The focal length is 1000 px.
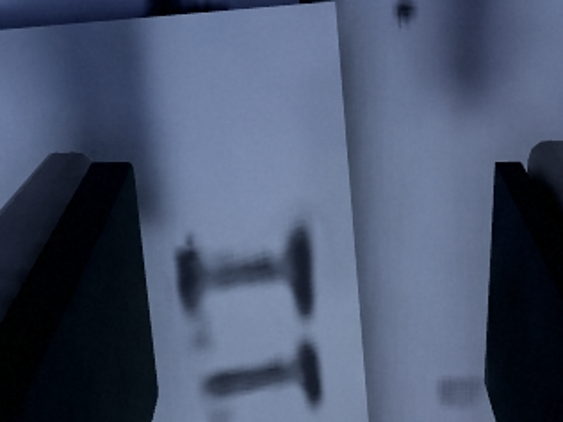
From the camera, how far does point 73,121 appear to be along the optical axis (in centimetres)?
9.4

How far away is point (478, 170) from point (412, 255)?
13 millimetres

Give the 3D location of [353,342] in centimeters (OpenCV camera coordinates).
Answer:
(0.8, 1.4, 10.3)

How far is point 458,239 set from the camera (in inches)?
4.47

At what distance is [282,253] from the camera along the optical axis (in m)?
0.099

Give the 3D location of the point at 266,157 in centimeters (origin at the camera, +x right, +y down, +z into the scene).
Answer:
(-0.1, -0.5, 9.5)

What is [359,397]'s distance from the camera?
106 millimetres

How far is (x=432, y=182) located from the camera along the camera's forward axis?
0.111 m

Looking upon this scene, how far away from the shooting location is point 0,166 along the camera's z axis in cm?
9.6

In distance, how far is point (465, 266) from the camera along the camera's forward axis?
0.115 m

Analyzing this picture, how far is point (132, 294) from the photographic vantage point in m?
0.076

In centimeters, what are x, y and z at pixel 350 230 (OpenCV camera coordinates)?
(0.7, 0.2, 9.8)

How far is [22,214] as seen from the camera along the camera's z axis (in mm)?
66

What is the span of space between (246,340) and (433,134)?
3.0 centimetres
